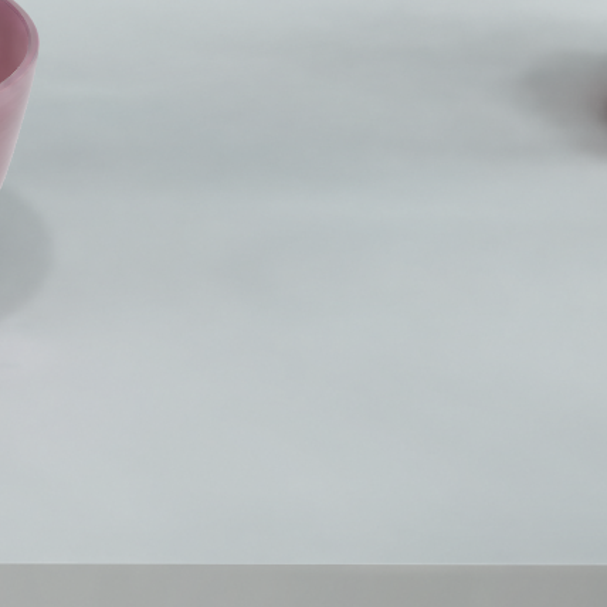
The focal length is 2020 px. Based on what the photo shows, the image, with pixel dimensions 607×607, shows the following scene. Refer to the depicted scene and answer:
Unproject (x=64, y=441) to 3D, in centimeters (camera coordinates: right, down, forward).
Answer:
(-6.0, 3.5, 50.3)

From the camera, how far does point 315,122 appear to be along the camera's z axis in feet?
2.30

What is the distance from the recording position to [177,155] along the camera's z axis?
666mm

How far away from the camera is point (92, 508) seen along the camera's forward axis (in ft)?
1.57

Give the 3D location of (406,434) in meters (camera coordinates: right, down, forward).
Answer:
(0.026, 0.034, 0.522)

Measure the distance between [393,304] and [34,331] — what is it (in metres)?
0.11

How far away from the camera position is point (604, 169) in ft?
2.25

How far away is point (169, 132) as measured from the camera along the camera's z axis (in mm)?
682

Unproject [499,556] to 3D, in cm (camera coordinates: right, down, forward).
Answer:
(4.6, 5.9, 47.7)

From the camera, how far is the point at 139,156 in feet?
2.17

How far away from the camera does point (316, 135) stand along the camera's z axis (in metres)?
0.69

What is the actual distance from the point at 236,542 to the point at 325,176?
0.21 metres

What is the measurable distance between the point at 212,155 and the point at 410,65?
0.12 m

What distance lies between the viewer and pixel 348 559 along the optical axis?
1.541 feet

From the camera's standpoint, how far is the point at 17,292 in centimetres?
57.0
